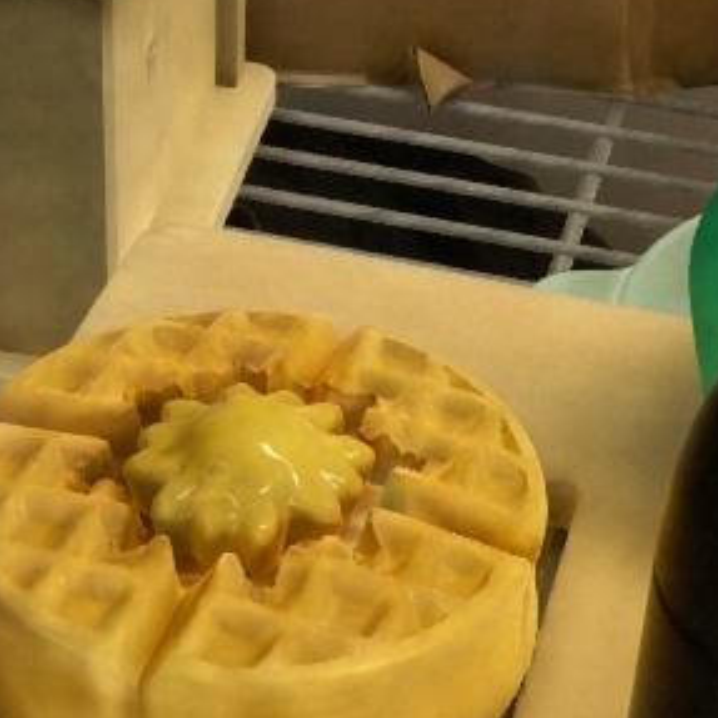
### How far back is point [31, 113] relative to point [288, 684], as seen by the camera?
216 mm

### Pick the nearer of the toy waffle at pixel [243, 641] and point [301, 296].
the toy waffle at pixel [243, 641]

### Is point [111, 128] more than 300 mm from where the picture was taken?
yes

### How much distance separates the camera from point [606, 629]?
284 mm

### Looking at this photo, is point [268, 216] or point [213, 11] farther from where the picture was taken?
point [268, 216]

### Distance of point [301, 296] relative to point [288, 684]?
107 mm

